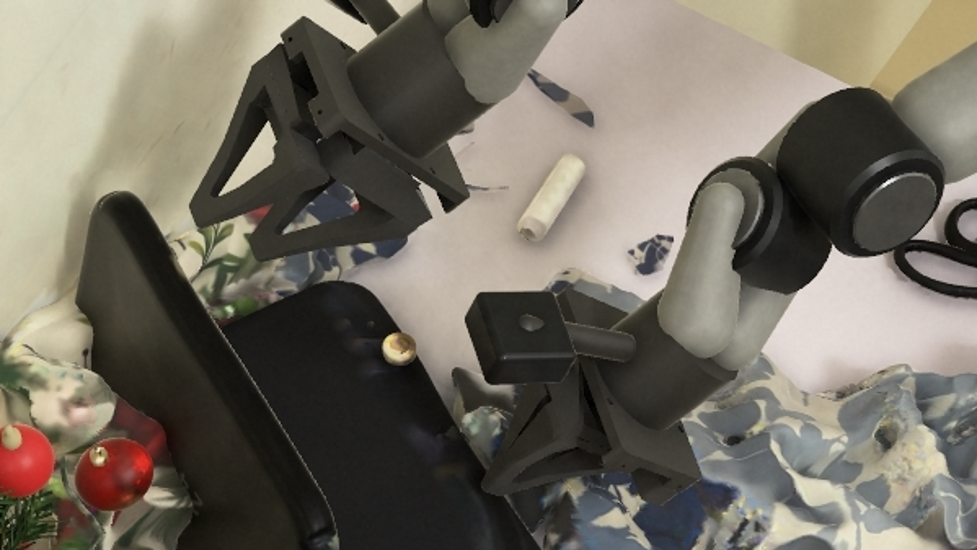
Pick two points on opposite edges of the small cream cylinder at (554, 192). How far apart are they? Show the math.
Actual size: about 5.7 cm
Opposite edges: (525, 238), (578, 156)
Apparent size = sqrt((578 - 525)^2 + (238 - 156)^2) = 98 px
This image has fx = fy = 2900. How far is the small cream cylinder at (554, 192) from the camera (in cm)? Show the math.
Distance = focal length * actual size / apparent size = 2900 * 5.7 / 98 = 168.7 cm
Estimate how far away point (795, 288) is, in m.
1.417
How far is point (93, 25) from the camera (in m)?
1.373
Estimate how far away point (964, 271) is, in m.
1.617
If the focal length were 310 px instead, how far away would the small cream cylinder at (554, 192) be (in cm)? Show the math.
Distance = focal length * actual size / apparent size = 310 * 5.7 / 98 = 18.0 cm
